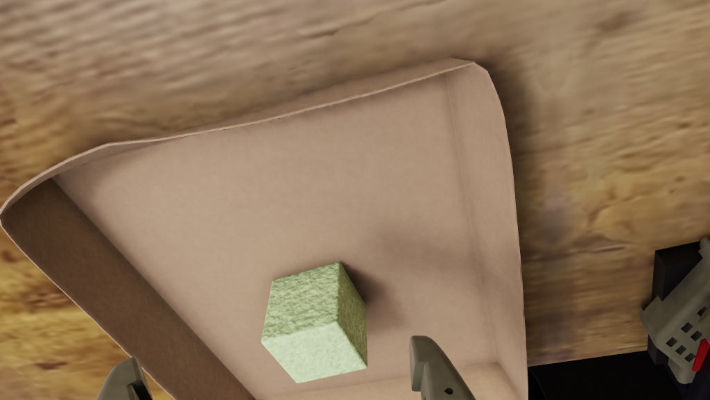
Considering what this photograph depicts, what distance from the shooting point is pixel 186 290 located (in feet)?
0.711

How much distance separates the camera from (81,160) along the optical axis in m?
0.148

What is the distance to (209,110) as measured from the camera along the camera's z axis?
0.532 ft

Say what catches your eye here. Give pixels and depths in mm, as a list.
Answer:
- green cube [312, 310]: 188 mm

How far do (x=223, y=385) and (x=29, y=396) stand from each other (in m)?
0.130

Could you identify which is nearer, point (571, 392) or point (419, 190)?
point (419, 190)

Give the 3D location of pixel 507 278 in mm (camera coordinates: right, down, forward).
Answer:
(60, 31, 183)

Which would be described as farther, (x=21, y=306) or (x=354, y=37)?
(x=21, y=306)

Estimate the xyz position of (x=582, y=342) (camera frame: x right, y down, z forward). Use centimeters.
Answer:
(11.9, 7.5, 24.5)

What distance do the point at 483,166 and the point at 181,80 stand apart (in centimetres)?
10.5

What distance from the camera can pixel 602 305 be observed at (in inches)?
8.91

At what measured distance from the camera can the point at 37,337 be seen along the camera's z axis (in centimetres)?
24.4

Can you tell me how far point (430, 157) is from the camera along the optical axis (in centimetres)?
17.1

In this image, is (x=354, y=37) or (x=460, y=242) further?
(x=460, y=242)

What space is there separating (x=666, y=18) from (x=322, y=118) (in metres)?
0.111

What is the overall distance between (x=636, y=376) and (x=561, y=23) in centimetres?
124.0

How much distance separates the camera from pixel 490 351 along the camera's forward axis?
0.247m

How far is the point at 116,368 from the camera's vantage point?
0.099 meters
